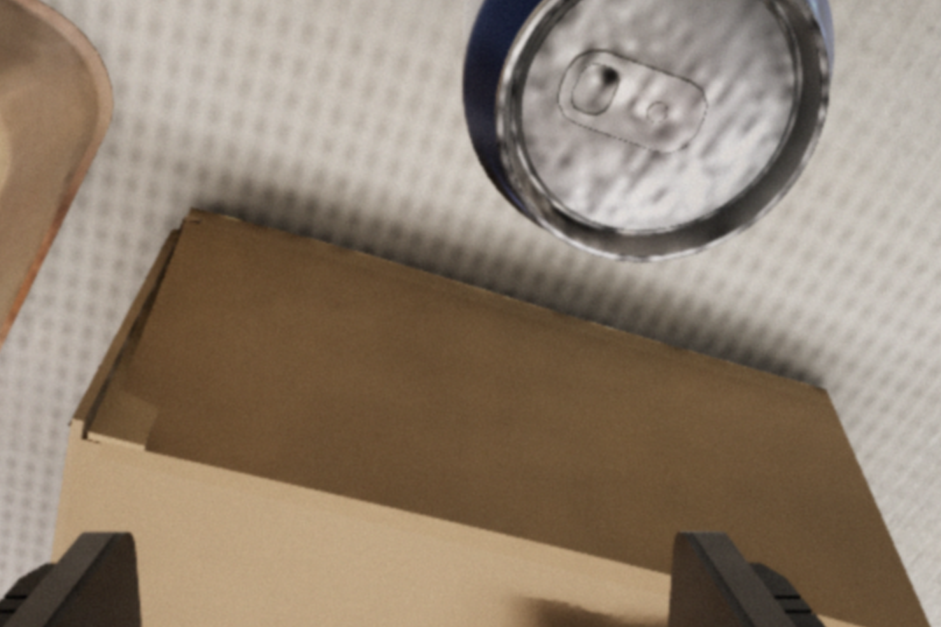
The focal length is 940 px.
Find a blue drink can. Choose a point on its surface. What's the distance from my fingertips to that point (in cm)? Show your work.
Where the fingertips would meet: at (405, 569), depth ≈ 15.7 cm
Blue drink can: at (708, 55), depth ≈ 15.3 cm
Ahead = object depth - fingertip depth = 15.3 - 15.7 = -0.4 cm
Right of the fingertips ≈ 4.9 cm
Down from the fingertips ≈ -8.4 cm
Distance = √(ahead² + right² + down²) = √((-0.4)² + 4.9² + (-8.4)²) = 9.7 cm
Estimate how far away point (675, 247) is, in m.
0.17
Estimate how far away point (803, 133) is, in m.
0.16
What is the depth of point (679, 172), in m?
0.17
